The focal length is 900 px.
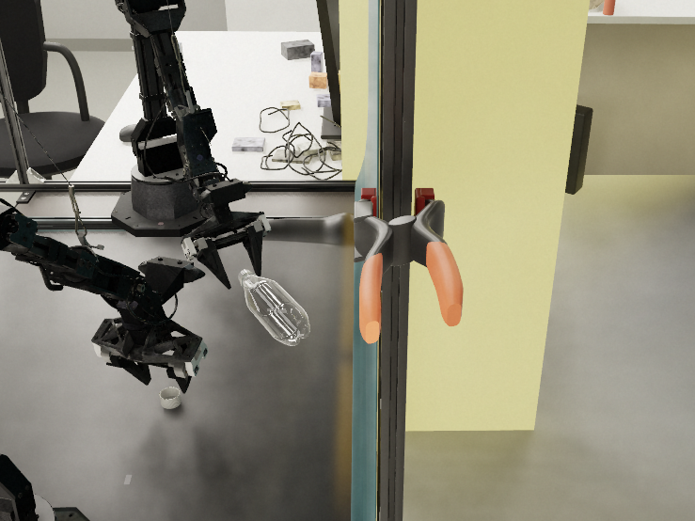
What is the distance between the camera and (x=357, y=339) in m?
1.406

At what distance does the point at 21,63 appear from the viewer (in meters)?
2.965

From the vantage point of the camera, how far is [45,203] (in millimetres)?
1911

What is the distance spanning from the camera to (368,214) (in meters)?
0.587

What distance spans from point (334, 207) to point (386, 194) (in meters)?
1.278

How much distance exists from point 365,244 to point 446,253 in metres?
0.107

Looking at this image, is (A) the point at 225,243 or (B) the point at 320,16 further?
(B) the point at 320,16

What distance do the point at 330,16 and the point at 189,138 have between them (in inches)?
27.83

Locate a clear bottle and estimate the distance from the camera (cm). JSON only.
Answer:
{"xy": [288, 324], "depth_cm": 142.0}

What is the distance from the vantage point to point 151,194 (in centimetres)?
174.6

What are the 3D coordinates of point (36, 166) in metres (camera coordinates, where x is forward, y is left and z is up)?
(2.742, 0.926, 0.278)

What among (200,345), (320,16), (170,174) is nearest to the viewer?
(200,345)

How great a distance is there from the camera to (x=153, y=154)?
5.725 ft

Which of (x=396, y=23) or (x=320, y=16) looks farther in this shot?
(x=320, y=16)

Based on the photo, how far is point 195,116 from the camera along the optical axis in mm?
1593

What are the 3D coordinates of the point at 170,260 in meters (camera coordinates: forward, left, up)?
(1.280, 0.248, 0.000)

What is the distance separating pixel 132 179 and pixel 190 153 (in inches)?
9.04

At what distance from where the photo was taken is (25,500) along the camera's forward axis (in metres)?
0.939
